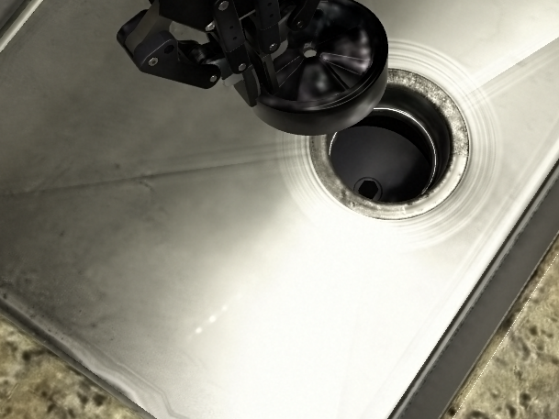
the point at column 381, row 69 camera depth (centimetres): 66
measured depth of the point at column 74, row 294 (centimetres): 76
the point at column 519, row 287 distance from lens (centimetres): 66
